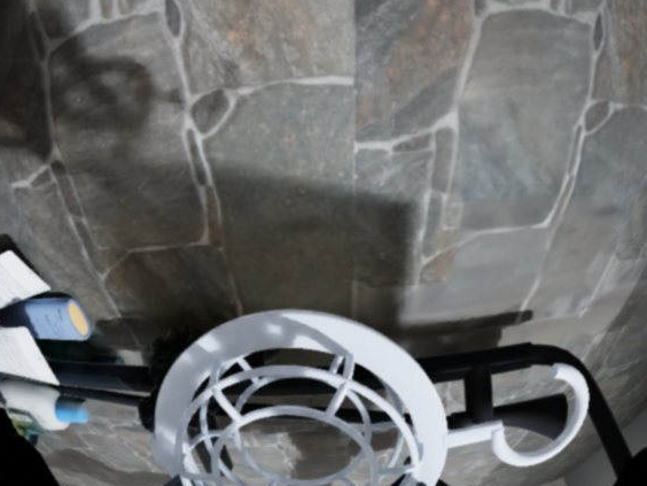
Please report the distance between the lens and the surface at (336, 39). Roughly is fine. Approx. 0.21 meters
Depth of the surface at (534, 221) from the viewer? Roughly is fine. Approx. 0.30 meters
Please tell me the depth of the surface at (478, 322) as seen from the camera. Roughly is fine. Approx. 0.38 meters
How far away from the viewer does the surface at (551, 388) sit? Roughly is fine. Approx. 0.52 meters
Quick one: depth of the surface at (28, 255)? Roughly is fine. Approx. 0.29 meters
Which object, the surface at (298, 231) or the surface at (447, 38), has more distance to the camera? The surface at (298, 231)
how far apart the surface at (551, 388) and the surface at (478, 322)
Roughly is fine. Approx. 0.30 meters
